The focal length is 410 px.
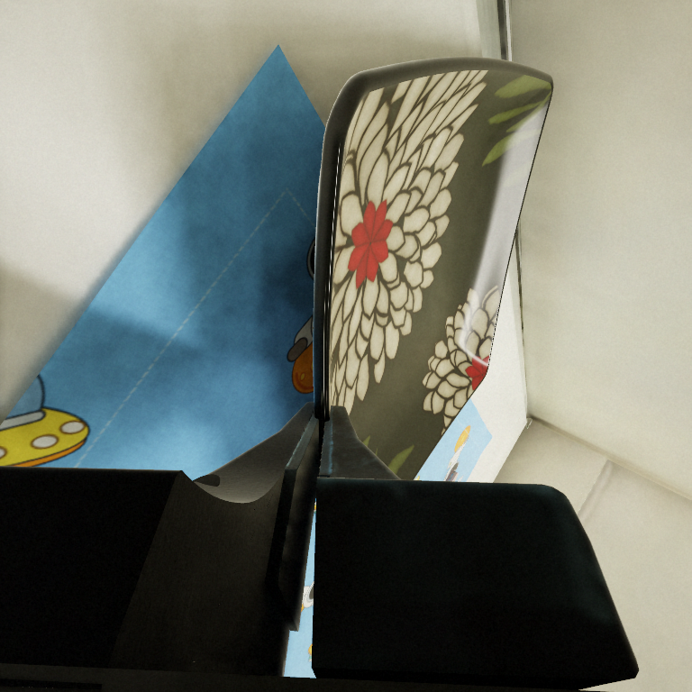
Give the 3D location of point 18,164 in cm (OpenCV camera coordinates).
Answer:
(-6.5, -3.6, 8.2)

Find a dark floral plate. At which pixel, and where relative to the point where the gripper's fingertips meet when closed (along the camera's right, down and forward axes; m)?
(456, 136), offset (0.052, -0.104, 0.028)

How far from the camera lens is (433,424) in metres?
0.255

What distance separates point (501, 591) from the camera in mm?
28

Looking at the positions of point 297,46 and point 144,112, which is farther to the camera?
point 297,46

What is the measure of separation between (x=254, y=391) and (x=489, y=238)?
17.1cm

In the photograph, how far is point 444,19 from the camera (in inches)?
6.22

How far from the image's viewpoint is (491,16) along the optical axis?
0.661ft

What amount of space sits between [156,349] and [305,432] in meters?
0.052

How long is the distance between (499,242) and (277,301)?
0.536ft

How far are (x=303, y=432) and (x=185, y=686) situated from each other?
8.5 cm

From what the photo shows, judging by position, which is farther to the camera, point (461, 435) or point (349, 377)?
point (461, 435)

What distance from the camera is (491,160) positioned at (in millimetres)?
215

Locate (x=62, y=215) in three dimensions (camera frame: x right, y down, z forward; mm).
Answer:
(-63, -29, 91)

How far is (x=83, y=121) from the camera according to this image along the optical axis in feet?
0.285

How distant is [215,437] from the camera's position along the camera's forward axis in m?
0.154

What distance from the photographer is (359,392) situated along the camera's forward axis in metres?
0.180
